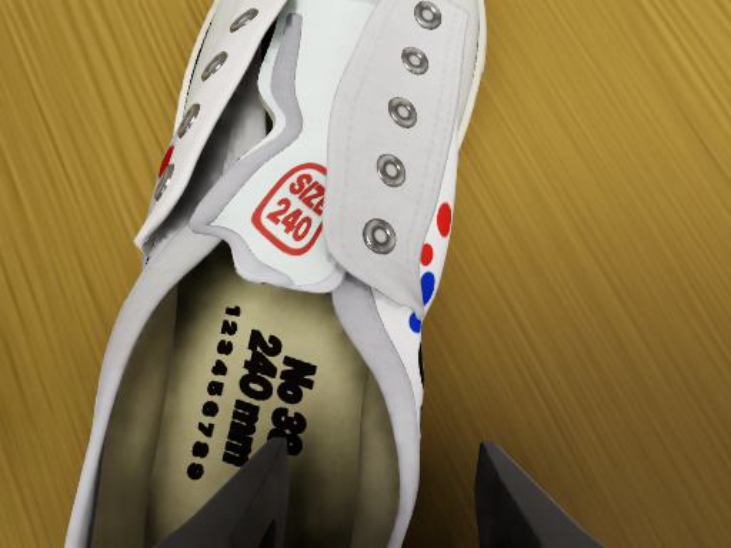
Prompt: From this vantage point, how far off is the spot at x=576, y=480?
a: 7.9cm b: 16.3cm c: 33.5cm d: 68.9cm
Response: b

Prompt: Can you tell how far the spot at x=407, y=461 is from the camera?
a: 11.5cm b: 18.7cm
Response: a

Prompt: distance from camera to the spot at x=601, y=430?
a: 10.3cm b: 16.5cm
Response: b

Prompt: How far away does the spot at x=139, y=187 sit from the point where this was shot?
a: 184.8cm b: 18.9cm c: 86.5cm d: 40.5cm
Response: b

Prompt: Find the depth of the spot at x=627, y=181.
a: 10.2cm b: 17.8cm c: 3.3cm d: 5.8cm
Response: b

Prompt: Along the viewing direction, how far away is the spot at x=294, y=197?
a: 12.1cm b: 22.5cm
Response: a

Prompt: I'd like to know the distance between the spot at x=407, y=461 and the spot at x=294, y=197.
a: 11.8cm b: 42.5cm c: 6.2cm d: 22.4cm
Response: c

